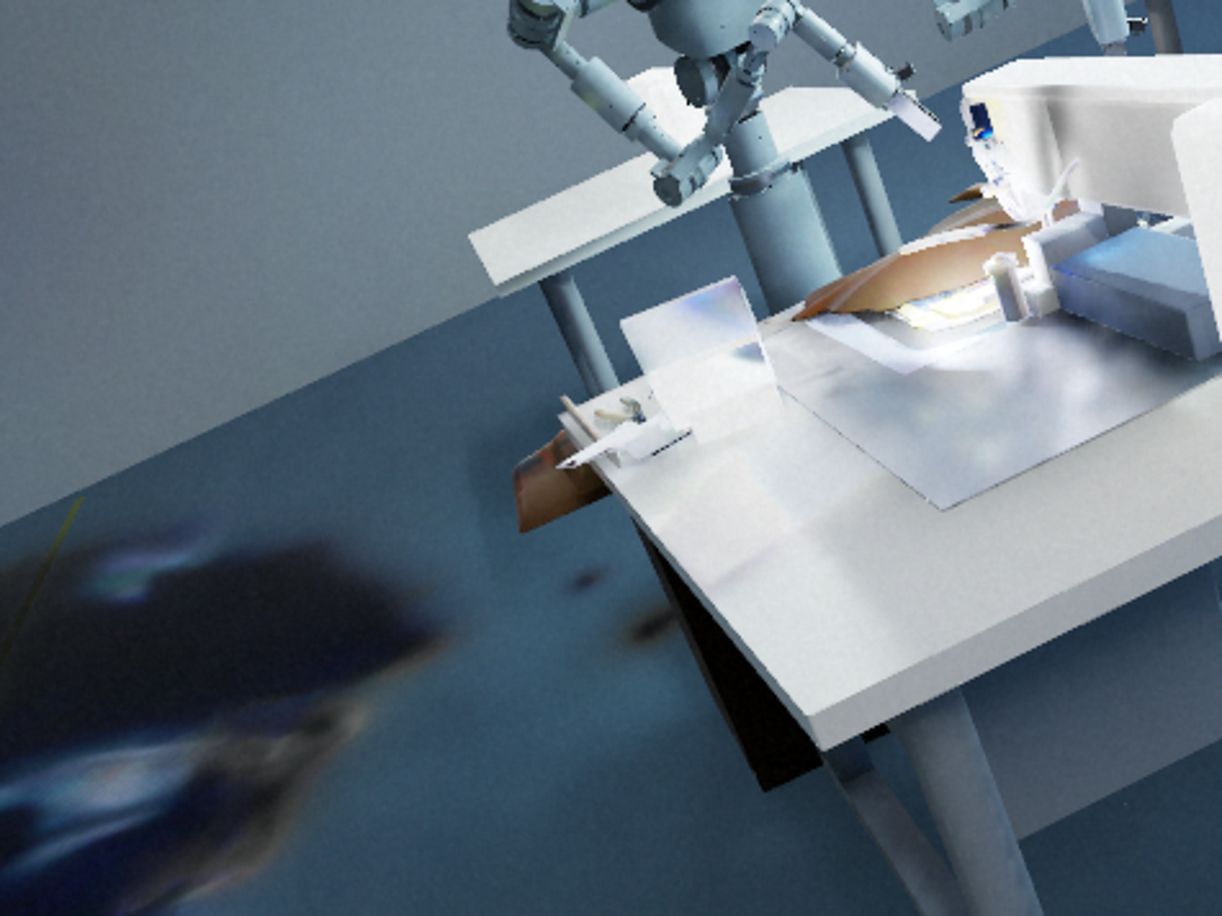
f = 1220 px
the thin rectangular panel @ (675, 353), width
about 0.5 feet
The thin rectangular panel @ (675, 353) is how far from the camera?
about 5.4 feet
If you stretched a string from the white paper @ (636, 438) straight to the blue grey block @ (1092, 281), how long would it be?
about 2.1 feet
